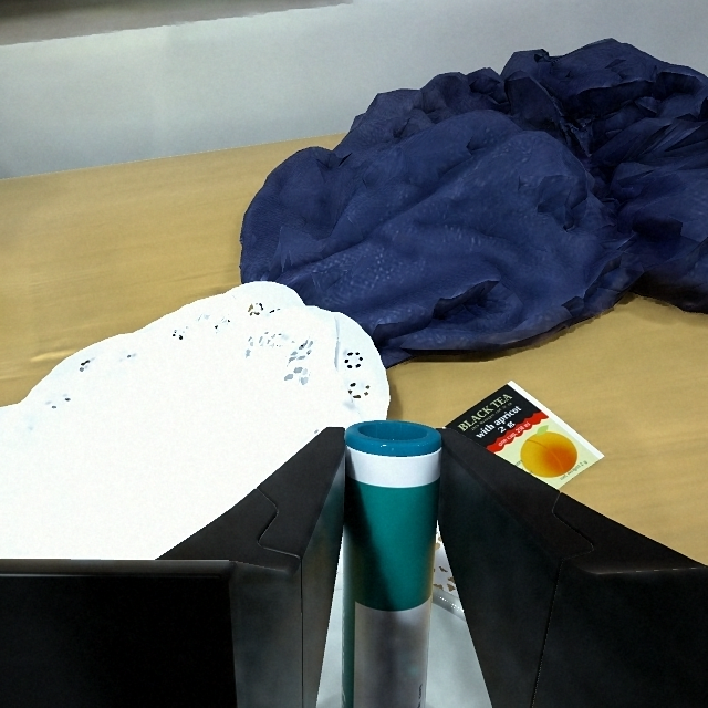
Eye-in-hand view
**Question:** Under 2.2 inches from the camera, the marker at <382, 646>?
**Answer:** no

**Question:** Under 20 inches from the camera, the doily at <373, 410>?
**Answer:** yes

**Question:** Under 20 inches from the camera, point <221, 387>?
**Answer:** yes

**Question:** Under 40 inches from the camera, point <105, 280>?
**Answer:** yes

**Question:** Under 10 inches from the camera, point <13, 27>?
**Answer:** no

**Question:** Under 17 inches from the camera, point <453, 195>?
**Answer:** yes

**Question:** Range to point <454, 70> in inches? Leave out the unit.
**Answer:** 24.7

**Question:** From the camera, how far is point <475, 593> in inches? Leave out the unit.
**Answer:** 3.0

